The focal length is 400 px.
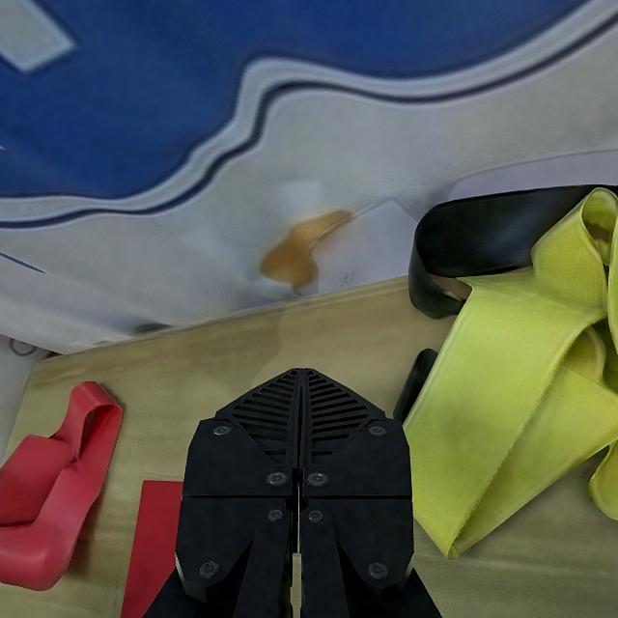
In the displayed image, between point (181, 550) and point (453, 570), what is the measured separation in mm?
192

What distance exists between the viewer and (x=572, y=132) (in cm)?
19.6

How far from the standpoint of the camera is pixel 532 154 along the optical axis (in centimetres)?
21.4

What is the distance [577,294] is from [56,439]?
1.449 feet

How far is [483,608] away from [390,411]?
10.6 centimetres

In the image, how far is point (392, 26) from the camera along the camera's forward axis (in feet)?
0.433

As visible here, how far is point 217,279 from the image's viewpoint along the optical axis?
1.009ft

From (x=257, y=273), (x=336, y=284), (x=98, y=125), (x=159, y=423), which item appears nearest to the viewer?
(x=98, y=125)

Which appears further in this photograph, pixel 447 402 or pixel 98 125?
pixel 447 402

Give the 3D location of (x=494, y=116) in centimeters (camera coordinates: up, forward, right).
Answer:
(9.1, 19.1, 8.8)

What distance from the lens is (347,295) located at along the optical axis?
11.85 inches

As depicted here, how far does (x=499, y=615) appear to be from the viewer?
195 mm

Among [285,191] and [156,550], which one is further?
[156,550]

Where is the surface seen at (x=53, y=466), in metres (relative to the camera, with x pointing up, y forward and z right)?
(-0.150, 0.384, -0.243)

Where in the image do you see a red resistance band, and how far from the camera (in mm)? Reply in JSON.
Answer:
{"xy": [41, 484], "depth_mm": 382}

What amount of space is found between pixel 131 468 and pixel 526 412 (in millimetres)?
315

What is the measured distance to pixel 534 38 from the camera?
144 millimetres

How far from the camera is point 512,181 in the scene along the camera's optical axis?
0.772 ft
